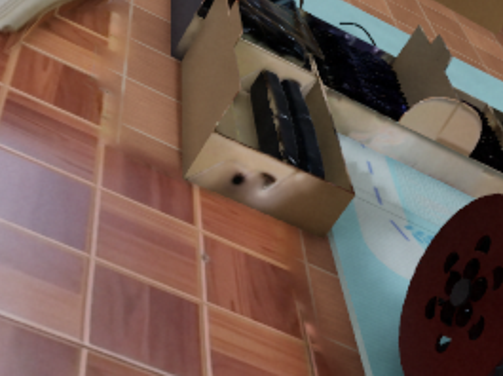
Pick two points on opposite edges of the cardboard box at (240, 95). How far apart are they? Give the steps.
Physical size ≈ 18.8 cm
Edge pixels: (182, 71), (337, 137)
Size in pixels = √((337 − 182)² + (137 − 71)²) = 168 px
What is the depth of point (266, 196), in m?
0.981
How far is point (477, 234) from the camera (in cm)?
81.2
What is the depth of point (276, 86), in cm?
116.0
